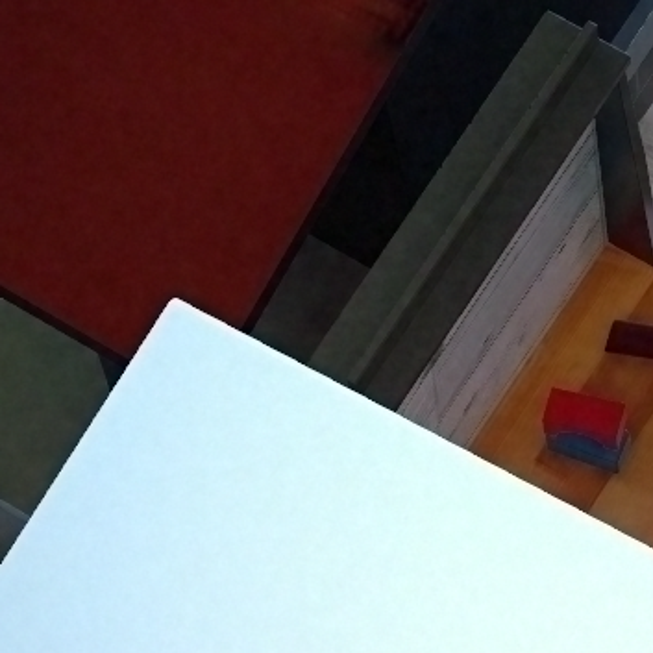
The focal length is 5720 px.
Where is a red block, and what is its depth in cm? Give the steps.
Location: (602, 418)
Edge pixels: (546, 409), (623, 427)
Size in pixels = sqrt((623 - 546)^2 + (427 - 409)^2) = 79 px
Real size: about 6.2 cm
Depth = focal length * real size / size in pixels = 5720 * 6.2 / 79 = 448.9 cm
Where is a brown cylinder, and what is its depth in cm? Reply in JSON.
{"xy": [646, 343], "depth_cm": 453.8}
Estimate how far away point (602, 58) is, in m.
4.25
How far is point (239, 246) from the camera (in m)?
4.41
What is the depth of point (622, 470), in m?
4.53
